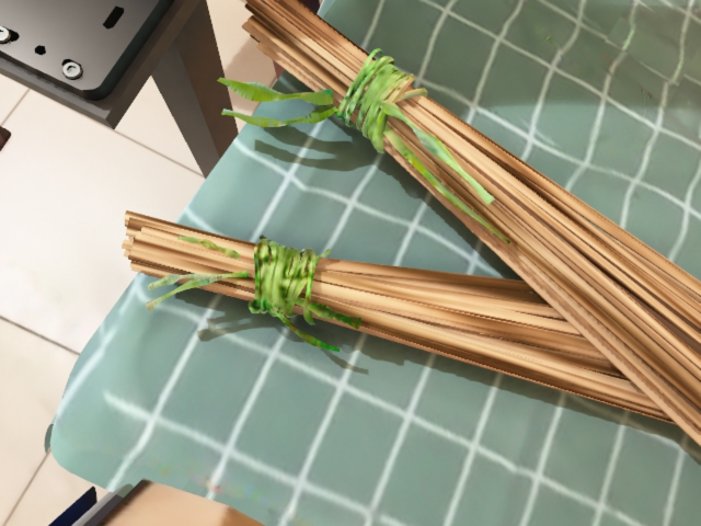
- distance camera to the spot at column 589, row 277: 20.2cm.
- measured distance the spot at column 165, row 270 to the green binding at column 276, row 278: 5.2cm.
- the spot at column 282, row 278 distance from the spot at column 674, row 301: 18.9cm.
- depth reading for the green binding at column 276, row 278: 19.2cm.
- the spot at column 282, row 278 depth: 19.4cm.
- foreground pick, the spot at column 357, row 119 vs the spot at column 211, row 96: The spot at column 357, row 119.
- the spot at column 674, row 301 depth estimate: 20.3cm.
